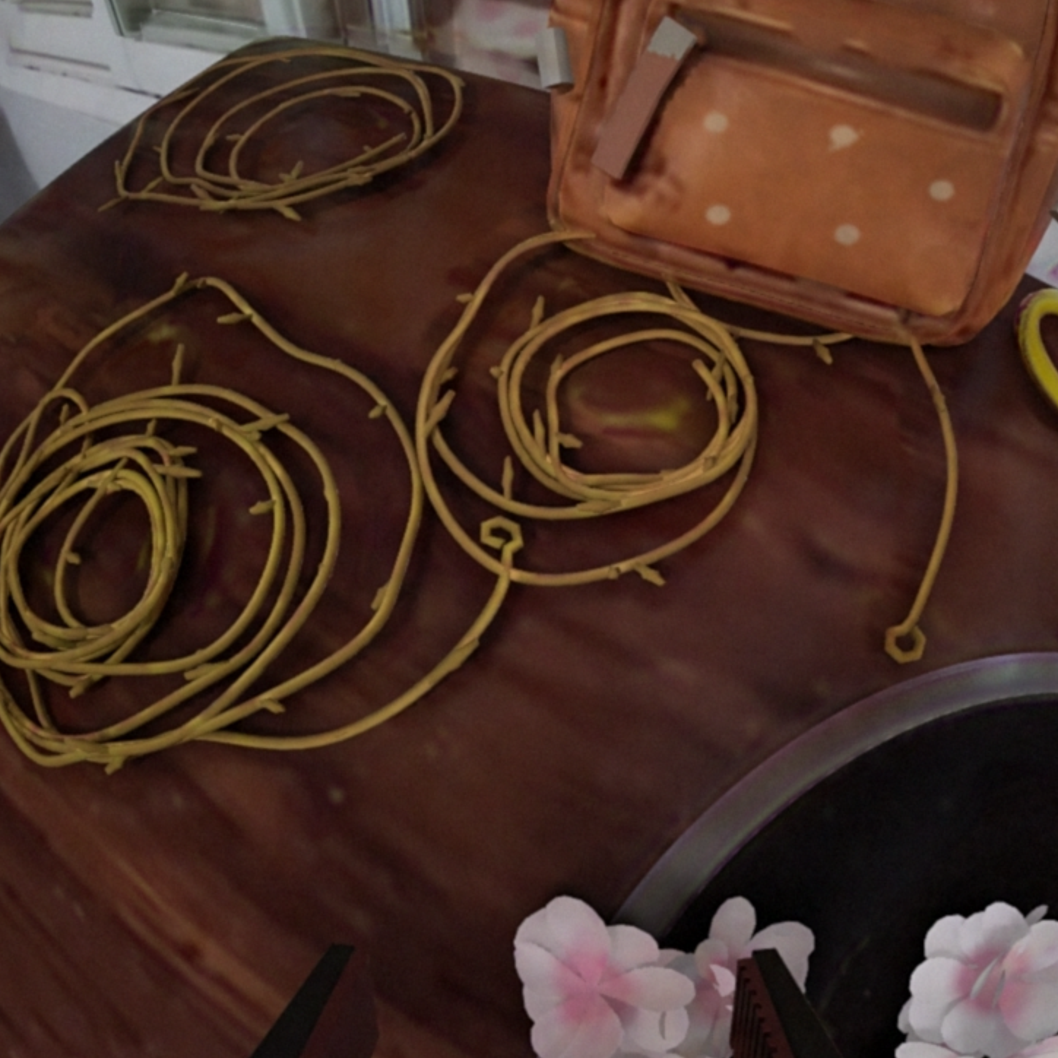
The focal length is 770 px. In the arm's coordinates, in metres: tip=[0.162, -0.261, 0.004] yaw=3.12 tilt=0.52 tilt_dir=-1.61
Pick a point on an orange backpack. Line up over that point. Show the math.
Orange backpack: at (842, 12)
Going straight down, the gripper lands at: (555, 973)
Error right in the picture ≈ 0.083 m
Error up in the picture ≈ 0.234 m
Picture right, in the arm's axes = (cos(yaw), sin(yaw)) = (cos(3.12), sin(3.12)) = (-1.000, 0.022)
Picture up, in the arm's axes = (-sin(yaw), cos(yaw)) = (-0.022, -1.000)
Move = error right × picture right + error up × picture up = 0.083 × (-1.000, 0.022) + 0.234 × (-0.022, -1.000) = (-0.088, -0.232) m
Goal = tip + move = (0.162, -0.261) + (-0.088, -0.232) = (0.074, -0.493) m
Length of the move = √((-0.088)² + (-0.232)²) = 0.248 m
Lined up to begin with (within 0.02 m)? 0.248 ≥ 0.02, so no
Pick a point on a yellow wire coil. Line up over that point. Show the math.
Yellow wire coil: at (639, 490)
Going straight down, the gripper lands at: (555, 973)
Error right in the picture ≈ 0.025 m
Error up in the picture ≈ 0.137 m
Picture right, in the arm's axes = (cos(yaw), sin(yaw)) = (cos(3.12), sin(3.12)) = (-1.000, 0.022)
Picture up, in the arm's axes = (-sin(yaw), cos(yaw)) = (-0.022, -1.000)
Move = error right × picture right + error up × picture up = 0.025 × (-1.000, 0.022) + 0.137 × (-0.022, -1.000) = (-0.028, -0.136) m
Goal = tip + move = (0.162, -0.261) + (-0.028, -0.136) = (0.134, -0.397) m
Length of the move = √((-0.028)² + (-0.136)²) = 0.139 m
Lined up to begin with (within 0.02 m)? 0.139 ≥ 0.02, so no
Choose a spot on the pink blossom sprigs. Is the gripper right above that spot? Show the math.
Pink blossom sprigs: at (985, 959)
Going straight down, the gripper lands at: (555, 973)
Error right in the picture ≈ 0.109 m
Error up in the picture ≈ -0.009 m
Picture right, in the arm's axes = (cos(yaw), sin(yaw)) = (cos(3.12), sin(3.12)) = (-1.000, 0.022)
Picture up, in the arm's axes = (-sin(yaw), cos(yaw)) = (-0.022, -1.000)
Move = error right × picture right + error up × picture up = 0.109 × (-1.000, 0.022) + (-0.009) × (-0.022, -1.000) = (-0.109, 0.011) m
Goal = tip + move = (0.162, -0.261) + (-0.109, 0.011) = (0.053, -0.250) m
Length of the move = √((-0.109)² + 0.011²) = 0.110 m
Lined up (within 0.02 m)? 0.110 ≥ 0.02, so no
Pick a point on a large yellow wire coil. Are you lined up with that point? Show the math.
Large yellow wire coil: at (81, 652)
Going straight down, the gripper lands at: (555, 973)
Error right in the picture ≈ -0.146 m
Error up in the picture ≈ 0.076 m
Picture right, in the arm's axes = (cos(yaw), sin(yaw)) = (cos(3.12), sin(3.12)) = (-1.000, 0.022)
Picture up, in the arm's axes = (-sin(yaw), cos(yaw)) = (-0.022, -1.000)
Move = error right × picture right + error up × picture up = -0.146 × (-1.000, 0.022) + 0.076 × (-0.022, -1.000) = (0.144, -0.079) m
Goal = tip + move = (0.162, -0.261) + (0.144, -0.079) = (0.306, -0.340) m
Length of the move = √(0.144² + (-0.079)²) = 0.164 m
Lined up (within 0.02 m)? 0.164 ≥ 0.02, so no
